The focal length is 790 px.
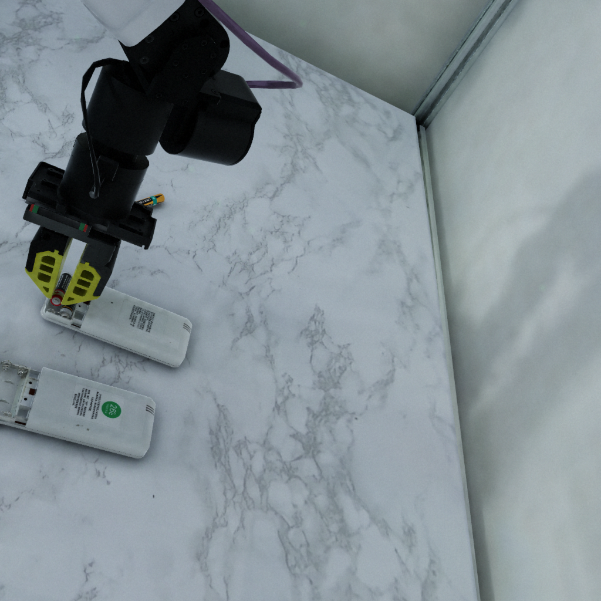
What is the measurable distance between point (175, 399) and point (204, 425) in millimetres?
34

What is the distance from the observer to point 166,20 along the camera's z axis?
50.3 cm

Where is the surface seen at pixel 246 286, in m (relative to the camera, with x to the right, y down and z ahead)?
(-0.057, -0.015, 0.833)

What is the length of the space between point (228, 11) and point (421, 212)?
0.475m

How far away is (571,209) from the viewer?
0.847m

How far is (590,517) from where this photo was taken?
0.648m

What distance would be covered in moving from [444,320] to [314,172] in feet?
0.856

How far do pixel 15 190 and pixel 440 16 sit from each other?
0.783 metres

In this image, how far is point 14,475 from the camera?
57.5cm

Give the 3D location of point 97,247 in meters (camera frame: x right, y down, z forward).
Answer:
(-0.157, -0.041, 0.607)

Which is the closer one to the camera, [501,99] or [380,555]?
[380,555]

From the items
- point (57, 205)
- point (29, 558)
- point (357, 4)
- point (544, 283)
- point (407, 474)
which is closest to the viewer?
point (29, 558)

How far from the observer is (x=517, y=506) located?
29.15 inches

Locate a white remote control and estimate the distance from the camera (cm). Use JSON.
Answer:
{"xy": [30, 394], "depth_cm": 60.7}

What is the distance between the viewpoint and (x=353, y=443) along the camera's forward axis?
2.483 feet

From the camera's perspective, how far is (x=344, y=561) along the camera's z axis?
26.07 inches

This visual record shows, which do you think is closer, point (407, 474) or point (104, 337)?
point (104, 337)

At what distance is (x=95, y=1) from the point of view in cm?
47.6
